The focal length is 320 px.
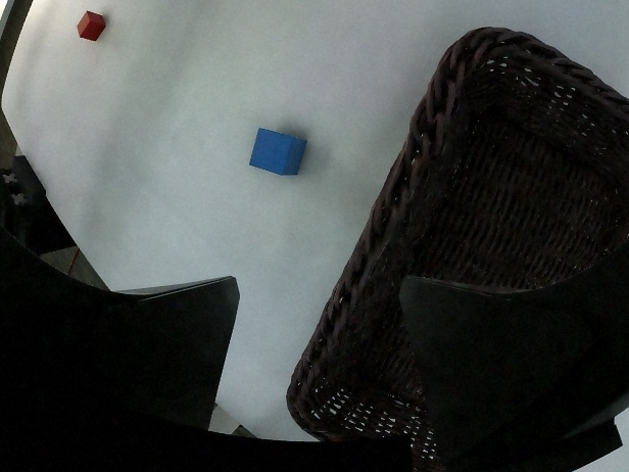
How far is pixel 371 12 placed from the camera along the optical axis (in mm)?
208

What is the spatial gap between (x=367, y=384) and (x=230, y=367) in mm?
152

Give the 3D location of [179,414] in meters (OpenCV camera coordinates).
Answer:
(-0.033, 0.044, 0.066)

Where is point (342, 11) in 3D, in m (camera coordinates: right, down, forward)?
(0.022, -0.179, 0.215)

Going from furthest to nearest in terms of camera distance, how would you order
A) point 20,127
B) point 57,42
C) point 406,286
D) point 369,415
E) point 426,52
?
point 20,127, point 57,42, point 369,415, point 426,52, point 406,286

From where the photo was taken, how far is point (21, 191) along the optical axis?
0.408 meters

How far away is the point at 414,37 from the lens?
7.96 inches

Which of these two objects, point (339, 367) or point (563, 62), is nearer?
point (563, 62)

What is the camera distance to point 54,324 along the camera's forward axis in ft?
0.106

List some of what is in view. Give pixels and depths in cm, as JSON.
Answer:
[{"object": "red block", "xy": [90, 28], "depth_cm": 29.2}, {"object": "small blue block", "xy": [281, 158], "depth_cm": 22.5}, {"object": "dark brown wicker basket", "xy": [347, 359], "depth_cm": 23.8}]

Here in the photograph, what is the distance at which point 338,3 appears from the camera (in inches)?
8.46

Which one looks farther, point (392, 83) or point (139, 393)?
point (392, 83)

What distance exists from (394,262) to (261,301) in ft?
0.454

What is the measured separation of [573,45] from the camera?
0.518ft

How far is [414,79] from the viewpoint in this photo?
0.686ft

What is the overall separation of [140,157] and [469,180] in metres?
0.319

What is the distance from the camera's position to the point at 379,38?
0.211 meters

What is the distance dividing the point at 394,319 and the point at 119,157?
0.339 meters
